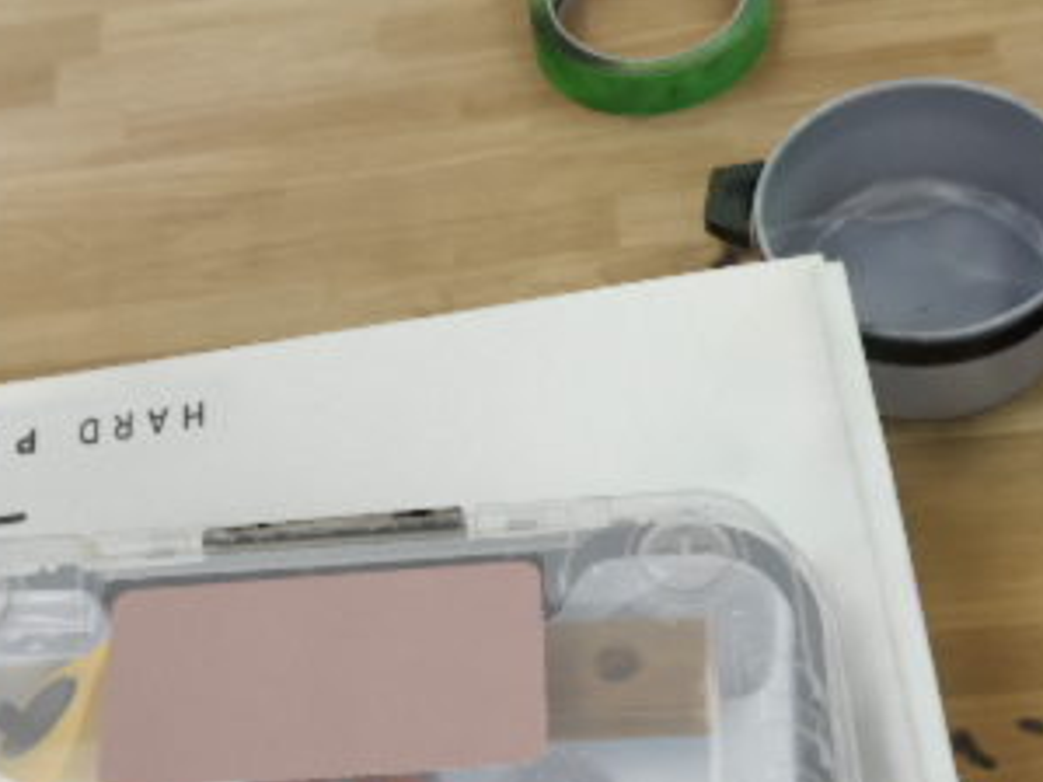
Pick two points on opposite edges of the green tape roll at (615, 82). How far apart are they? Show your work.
Real size ~ 9.9 cm
Edges: (530, 8), (766, 8)
Size in pixels = 766 - 530 = 236 px
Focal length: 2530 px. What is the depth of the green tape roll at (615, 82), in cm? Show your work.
Depth = focal length * real size / size in pixels = 2530 * 9.9 / 236 = 106.1 cm
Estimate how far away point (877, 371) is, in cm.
92.1
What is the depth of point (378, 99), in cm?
109.1
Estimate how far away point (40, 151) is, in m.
1.11
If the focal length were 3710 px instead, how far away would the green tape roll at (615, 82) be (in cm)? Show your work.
Depth = focal length * real size / size in pixels = 3710 * 9.9 / 236 = 155.6 cm
